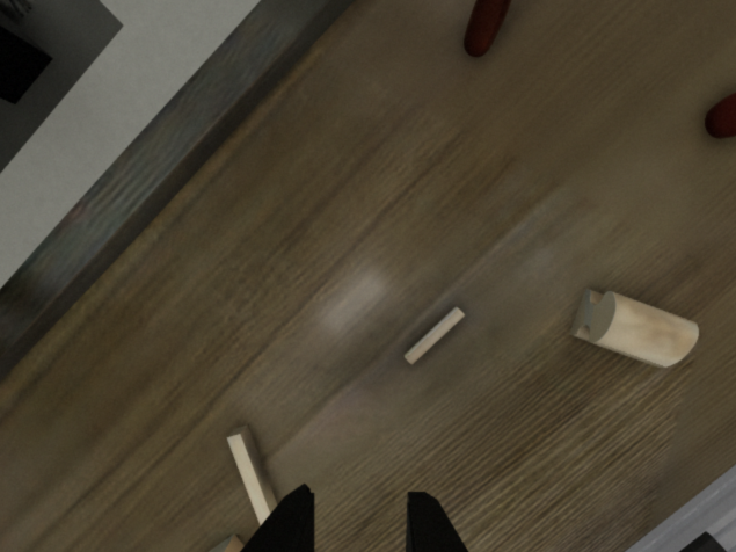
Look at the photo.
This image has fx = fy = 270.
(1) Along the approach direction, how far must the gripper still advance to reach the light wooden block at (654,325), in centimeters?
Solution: About 5.1 cm.
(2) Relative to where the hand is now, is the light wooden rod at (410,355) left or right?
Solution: Right.
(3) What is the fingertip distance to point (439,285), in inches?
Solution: About 5.0 in.
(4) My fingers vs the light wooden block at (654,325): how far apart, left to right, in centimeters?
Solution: Right: 16.1 cm.
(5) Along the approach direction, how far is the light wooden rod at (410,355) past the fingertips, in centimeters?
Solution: About 7.6 cm.
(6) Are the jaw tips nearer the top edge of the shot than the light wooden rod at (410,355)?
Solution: No.
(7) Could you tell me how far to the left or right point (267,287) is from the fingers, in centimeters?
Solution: Left: 7.1 cm.
